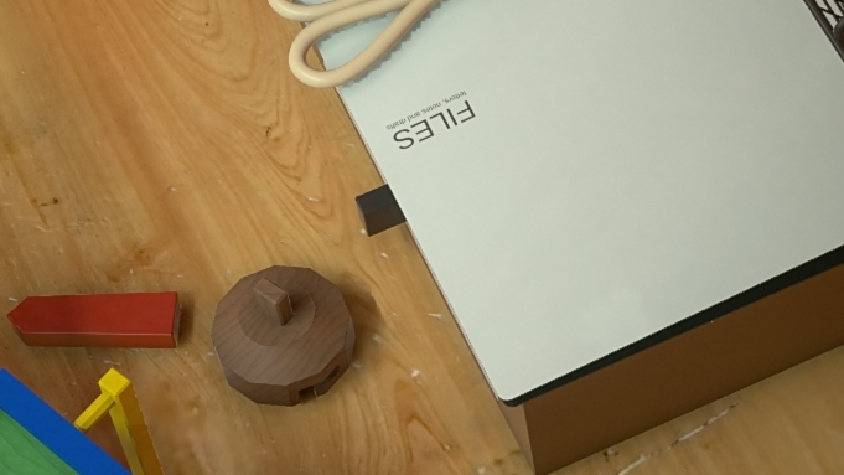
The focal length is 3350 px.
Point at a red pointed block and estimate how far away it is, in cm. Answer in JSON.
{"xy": [87, 314], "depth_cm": 166.4}
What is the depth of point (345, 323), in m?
1.633
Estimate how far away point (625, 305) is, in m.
1.544
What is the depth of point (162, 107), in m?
1.747
